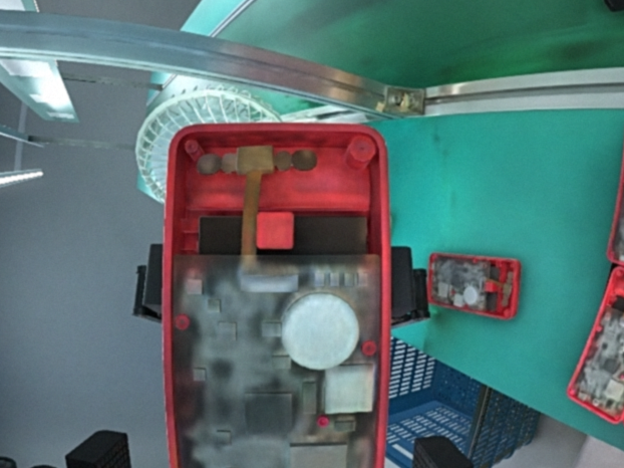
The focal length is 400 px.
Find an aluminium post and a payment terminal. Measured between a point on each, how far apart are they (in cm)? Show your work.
Aluminium post: pixel (79, 44), depth ≈ 32.8 cm
Payment terminal: pixel (265, 446), depth ≈ 10.1 cm
Difference in the image plane ≈ 31.5 cm
Depth difference = 32.8 - 10.1 = 22.7 cm
Total distance = √(difference in the image plane² + depth difference²) = √(31.5² + 22.7²) = 38.8 cm
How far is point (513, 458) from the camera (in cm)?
98.0
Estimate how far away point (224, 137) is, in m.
0.11
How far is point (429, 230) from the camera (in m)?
0.48
